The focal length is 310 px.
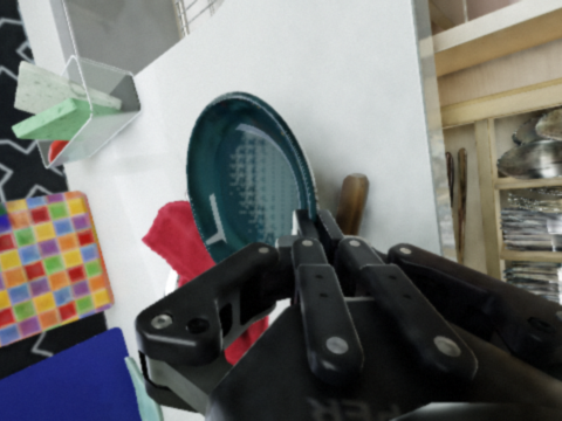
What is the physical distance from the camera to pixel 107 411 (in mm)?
558

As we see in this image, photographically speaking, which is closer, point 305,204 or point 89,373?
point 305,204

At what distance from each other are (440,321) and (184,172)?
1.005 feet

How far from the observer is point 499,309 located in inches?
3.83

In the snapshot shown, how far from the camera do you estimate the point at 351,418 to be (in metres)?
0.062

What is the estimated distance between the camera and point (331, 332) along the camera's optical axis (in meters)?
0.074

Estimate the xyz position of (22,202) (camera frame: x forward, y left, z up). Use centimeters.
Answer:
(48.6, 43.1, 1.3)

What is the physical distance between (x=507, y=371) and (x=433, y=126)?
0.152m

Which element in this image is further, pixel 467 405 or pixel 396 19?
pixel 396 19

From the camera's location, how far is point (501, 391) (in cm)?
7.1

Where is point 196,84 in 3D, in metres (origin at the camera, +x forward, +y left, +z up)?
(0.295, 0.083, 0.122)

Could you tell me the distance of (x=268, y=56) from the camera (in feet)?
0.779

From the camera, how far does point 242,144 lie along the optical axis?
210mm

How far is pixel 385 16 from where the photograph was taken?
18.3 centimetres

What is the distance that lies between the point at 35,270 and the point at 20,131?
321mm

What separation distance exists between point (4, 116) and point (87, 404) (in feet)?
1.768
